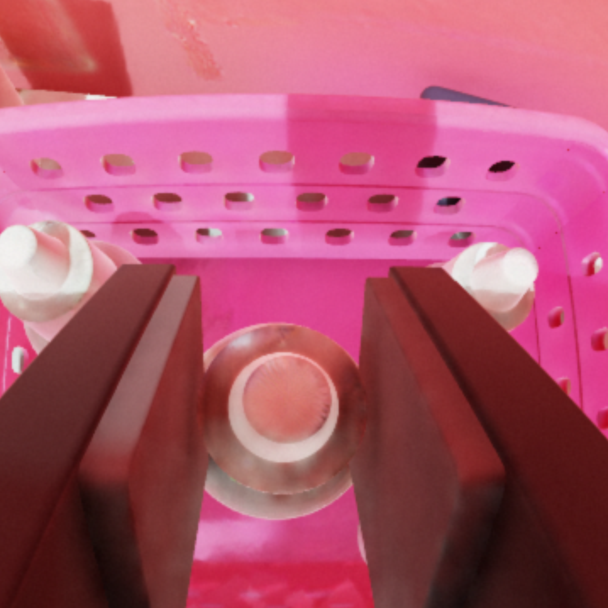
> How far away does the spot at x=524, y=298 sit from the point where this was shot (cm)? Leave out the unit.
9.7
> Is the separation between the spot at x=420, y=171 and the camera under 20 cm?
Yes
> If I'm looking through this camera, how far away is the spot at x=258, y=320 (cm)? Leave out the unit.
14.7
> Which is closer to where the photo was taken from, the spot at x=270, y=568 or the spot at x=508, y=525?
spot at x=508, y=525
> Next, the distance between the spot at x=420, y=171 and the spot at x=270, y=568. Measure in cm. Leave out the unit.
10.4
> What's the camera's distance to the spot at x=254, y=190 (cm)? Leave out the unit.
12.1
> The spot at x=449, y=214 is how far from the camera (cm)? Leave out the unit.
13.3
